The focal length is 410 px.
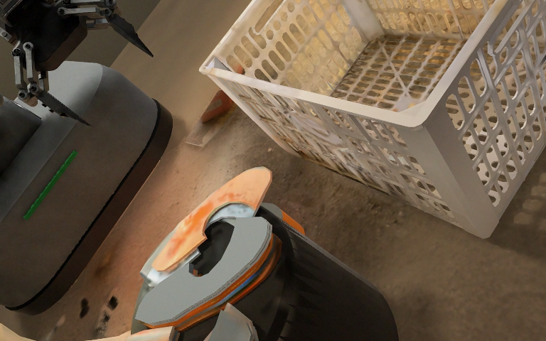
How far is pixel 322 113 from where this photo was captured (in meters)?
0.45

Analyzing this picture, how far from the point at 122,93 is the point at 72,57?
90.9cm

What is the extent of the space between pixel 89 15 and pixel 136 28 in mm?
1440

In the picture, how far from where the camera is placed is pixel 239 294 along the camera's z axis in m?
0.36

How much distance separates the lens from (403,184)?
492 millimetres

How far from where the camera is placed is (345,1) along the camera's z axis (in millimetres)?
724

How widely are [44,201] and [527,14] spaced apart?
83.7 centimetres

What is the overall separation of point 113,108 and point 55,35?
0.44m

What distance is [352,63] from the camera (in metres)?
0.78

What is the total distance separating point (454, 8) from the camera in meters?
0.61

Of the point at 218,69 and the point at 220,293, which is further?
the point at 218,69

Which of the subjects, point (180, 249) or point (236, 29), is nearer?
point (180, 249)

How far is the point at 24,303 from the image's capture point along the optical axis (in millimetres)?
878

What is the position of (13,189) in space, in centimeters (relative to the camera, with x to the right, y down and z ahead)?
(-50.6, 3.7, 80.6)

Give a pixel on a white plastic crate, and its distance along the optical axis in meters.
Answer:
[428,123], 0.332 meters

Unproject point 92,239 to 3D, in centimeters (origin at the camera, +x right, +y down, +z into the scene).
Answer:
(-38.8, 14.8, 89.1)

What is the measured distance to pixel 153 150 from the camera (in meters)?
0.94
